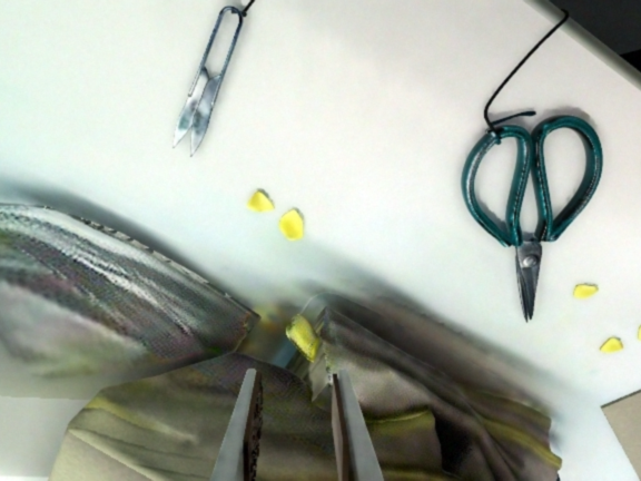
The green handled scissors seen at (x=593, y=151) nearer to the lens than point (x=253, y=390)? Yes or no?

no

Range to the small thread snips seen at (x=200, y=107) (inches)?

11.5 in

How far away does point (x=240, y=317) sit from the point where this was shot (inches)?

14.7 in

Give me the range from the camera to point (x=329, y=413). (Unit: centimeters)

32.2 cm

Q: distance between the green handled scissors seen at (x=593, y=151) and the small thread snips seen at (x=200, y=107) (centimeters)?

27.9 cm

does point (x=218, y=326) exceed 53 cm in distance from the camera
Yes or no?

no

